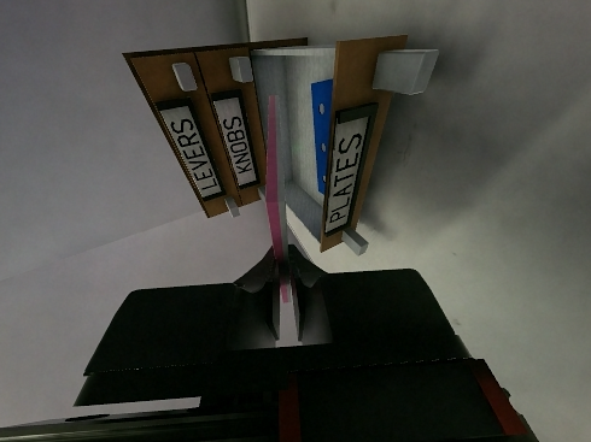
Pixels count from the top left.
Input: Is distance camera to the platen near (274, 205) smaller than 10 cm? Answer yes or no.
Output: Yes.
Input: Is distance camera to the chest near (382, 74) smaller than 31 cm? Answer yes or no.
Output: Yes.
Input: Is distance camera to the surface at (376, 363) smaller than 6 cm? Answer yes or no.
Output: Yes.
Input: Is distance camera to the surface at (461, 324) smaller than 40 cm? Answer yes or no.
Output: Yes.
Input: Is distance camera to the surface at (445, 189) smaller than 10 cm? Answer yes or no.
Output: No.
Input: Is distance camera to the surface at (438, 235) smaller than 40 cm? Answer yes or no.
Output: Yes.
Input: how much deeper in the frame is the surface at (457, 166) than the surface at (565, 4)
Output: Roughly 5.9 cm.
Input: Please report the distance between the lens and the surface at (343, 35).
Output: Roughly 19.7 cm.
